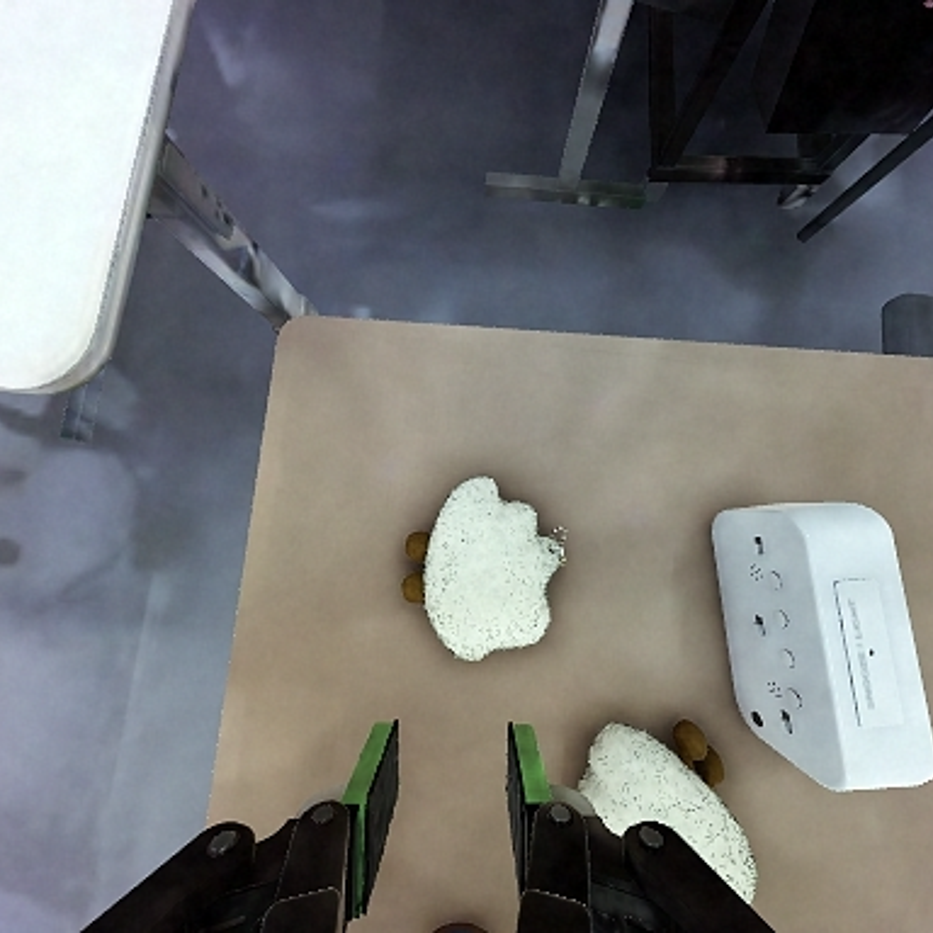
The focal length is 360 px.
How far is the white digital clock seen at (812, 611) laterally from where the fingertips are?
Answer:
Taken left-right from the claw, the white digital clock is located 6.7 inches right.
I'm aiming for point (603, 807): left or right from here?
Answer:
To bring the tool in line with point (603, 807), nudge it right.
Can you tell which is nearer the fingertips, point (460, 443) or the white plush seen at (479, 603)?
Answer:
In the comparison of point (460, 443) and the white plush seen at (479, 603), the gripper's nearest is the white plush seen at (479, 603).
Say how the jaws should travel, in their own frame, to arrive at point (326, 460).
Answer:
The arm brings its fingertips to point (326, 460) by translating the gripper 3.8 inches left, 4.6 inches up and 4.4 inches forward.
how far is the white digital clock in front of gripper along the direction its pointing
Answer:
The along-axis distance from the fingertips to the white digital clock works out to 1.7 inches.
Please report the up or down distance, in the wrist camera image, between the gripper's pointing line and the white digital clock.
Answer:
On the wrist cam picture, the white digital clock is away from where the fingers aim, vertically, by 1.4 inches up.
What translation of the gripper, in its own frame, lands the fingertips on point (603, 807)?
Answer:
In gripper coordinates, the offset from the fingertips to point (603, 807) is 3.0 inches right, 3.1 inches down and 3.1 inches forward.
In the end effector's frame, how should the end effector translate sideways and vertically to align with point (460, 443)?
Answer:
Aligning the claw with point (460, 443) in the end effector's frame takes 0.2 inches left and 5.1 inches up.
